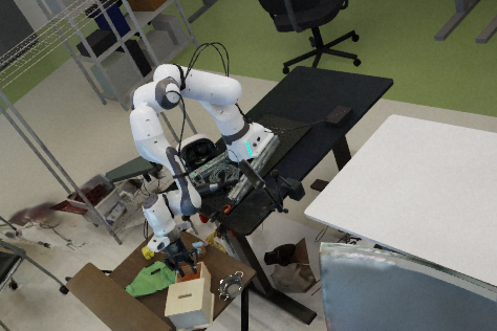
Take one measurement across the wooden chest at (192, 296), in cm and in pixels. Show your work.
True size ~ 18.9 cm
Edges: (166, 300), (213, 293)
Size in the image = sqrt((213 - 166)**2 + (300 - 293)**2) = 48 px
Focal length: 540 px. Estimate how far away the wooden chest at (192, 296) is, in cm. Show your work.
Depth = focal length * true size / size in the image = 540 * 18.9 / 48 = 212.6 cm
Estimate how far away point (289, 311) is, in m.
2.75
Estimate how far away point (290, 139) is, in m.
2.43
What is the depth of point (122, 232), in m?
3.81
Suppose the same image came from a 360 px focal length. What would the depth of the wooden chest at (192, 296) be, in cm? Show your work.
Depth = focal length * true size / size in the image = 360 * 18.9 / 48 = 141.7 cm
